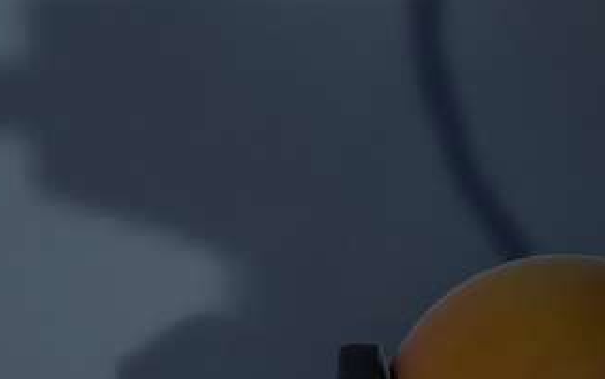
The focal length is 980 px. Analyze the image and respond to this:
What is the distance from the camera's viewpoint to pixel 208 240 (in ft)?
0.71

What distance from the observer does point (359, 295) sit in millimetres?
219

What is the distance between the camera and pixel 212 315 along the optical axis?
0.723 ft

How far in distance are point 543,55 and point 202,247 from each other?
85 millimetres

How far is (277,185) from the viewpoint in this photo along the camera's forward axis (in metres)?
0.21

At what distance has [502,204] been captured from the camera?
0.700 ft

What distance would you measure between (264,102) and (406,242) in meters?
0.04

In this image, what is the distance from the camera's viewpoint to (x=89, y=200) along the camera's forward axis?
0.22 meters

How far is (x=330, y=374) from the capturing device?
22.3 cm

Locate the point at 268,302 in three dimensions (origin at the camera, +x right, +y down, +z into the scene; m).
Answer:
(-0.007, 0.025, 0.220)

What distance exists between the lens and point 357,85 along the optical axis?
0.685 ft

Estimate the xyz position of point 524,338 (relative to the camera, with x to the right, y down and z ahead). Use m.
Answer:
(0.030, 0.020, 0.132)

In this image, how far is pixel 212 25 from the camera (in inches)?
8.14

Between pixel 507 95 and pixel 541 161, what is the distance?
0.02m

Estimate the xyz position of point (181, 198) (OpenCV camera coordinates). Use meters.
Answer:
(-0.026, 0.002, 0.215)

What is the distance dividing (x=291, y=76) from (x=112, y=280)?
60mm
